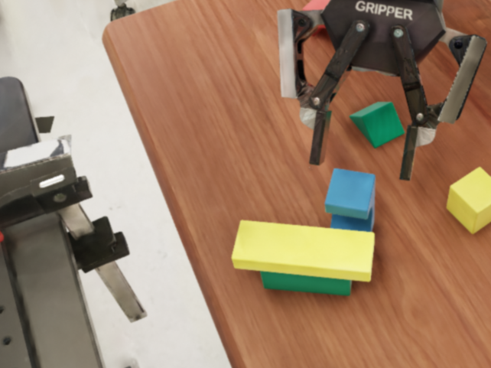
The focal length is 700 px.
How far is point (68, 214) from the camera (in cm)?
55.2
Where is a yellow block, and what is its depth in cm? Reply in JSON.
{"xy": [465, 204], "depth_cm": 49.0}
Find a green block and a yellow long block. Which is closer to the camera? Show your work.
Green block: pixel (382, 118), depth ≈ 55.6 cm
Yellow long block: pixel (336, 249), depth ≈ 45.0 cm
Comparison: 45.0 < 55.6
Answer: yellow long block
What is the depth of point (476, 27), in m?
0.64
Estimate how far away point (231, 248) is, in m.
0.50
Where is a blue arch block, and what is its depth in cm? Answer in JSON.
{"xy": [347, 210], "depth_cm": 45.3}
